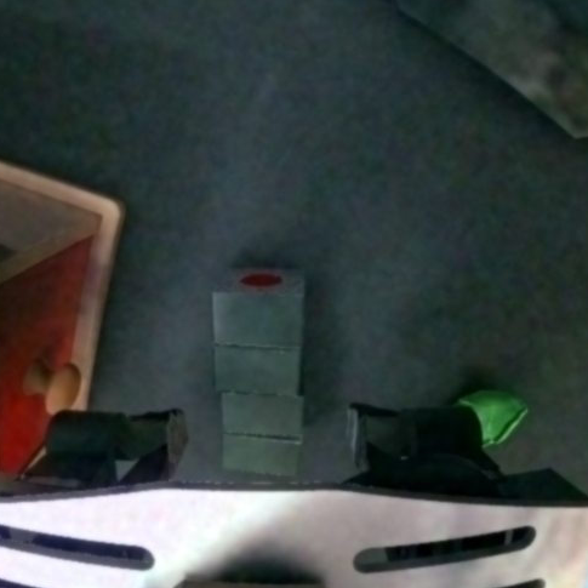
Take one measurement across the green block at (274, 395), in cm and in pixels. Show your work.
Physical size ≈ 3.7 cm
Opposite edges: (219, 394), (304, 397)
Apparent size = √((304 - 219)² + (397 - 394)²) = 85 px
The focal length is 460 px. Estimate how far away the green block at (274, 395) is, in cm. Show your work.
Depth = focal length × physical size / apparent size = 460 × 3.7 / 85 = 20.0 cm
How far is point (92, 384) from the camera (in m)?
0.250
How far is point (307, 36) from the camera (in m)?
0.182
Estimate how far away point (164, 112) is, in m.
0.198
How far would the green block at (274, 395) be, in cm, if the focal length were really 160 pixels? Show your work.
Depth = focal length × physical size / apparent size = 160 × 3.7 / 85 = 7.0 cm
